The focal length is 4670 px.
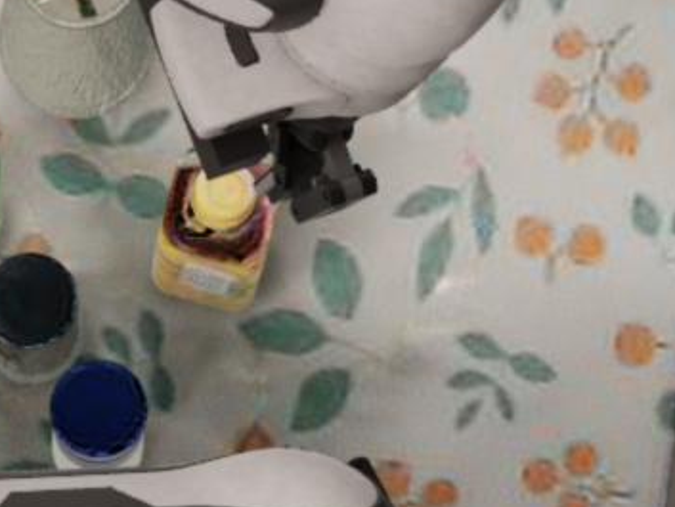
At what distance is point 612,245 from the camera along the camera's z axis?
2.546 meters

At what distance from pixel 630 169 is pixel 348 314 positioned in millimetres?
174

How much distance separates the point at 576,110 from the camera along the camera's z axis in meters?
2.558

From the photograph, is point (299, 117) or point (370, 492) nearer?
point (370, 492)

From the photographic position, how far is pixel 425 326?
8.311ft

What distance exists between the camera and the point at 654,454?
2.529 m

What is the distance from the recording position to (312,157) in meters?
2.209

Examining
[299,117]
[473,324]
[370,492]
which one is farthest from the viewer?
[473,324]

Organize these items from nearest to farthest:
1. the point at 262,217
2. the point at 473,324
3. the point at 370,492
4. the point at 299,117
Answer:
the point at 370,492, the point at 299,117, the point at 262,217, the point at 473,324

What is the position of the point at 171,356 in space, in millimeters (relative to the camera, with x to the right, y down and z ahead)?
(-90, 56, 2522)

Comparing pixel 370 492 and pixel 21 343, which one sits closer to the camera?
pixel 370 492

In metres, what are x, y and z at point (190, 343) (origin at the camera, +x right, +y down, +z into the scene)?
(-0.079, 0.049, 2.524)

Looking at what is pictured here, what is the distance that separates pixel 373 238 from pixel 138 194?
0.130 m

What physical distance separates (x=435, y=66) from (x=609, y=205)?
518 mm

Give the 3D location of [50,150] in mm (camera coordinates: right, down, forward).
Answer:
(-155, -56, 2537)

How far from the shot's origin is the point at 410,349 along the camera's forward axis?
8.302ft

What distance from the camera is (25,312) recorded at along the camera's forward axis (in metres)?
2.413

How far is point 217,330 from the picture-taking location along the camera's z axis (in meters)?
2.526

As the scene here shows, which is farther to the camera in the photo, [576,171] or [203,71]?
[576,171]

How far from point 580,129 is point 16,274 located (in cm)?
33.9

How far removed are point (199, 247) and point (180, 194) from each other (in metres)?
0.029

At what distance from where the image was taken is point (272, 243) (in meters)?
2.536

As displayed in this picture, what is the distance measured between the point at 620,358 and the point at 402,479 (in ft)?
0.447
